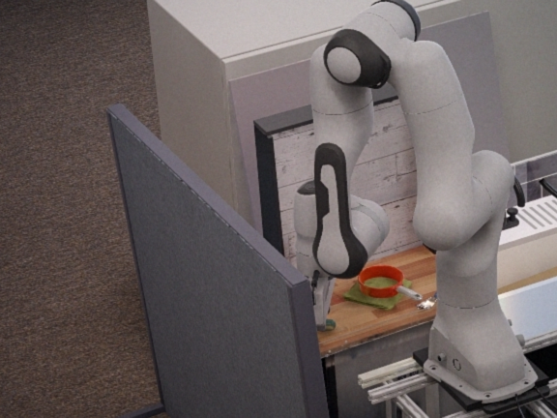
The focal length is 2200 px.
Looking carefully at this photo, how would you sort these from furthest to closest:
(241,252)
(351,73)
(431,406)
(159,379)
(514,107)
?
(514,107)
(159,379)
(431,406)
(241,252)
(351,73)

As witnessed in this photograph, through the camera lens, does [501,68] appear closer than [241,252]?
No

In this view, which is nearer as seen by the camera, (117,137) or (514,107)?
(117,137)

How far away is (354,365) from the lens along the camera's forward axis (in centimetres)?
423.2

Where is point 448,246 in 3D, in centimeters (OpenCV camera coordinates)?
(29.5, 6.5, 382.8)

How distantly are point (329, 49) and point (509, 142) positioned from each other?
1.588m

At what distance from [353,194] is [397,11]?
585 millimetres

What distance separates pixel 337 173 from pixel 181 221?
543mm

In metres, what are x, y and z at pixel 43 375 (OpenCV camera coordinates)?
(-0.547, 0.388, 5.118)

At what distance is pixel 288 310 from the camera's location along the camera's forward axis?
3.965 meters

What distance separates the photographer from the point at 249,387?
4335mm

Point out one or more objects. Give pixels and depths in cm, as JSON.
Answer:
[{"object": "green cloth", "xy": [391, 303], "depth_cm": 427.5}, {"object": "red pot", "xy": [384, 271], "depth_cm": 435.4}]

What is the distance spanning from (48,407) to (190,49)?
34.49 inches

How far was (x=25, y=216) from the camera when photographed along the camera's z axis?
18.990ft

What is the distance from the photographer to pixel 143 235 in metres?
4.641

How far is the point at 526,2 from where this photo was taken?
5.146 m

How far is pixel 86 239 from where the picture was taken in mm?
5659

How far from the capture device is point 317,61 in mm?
3894
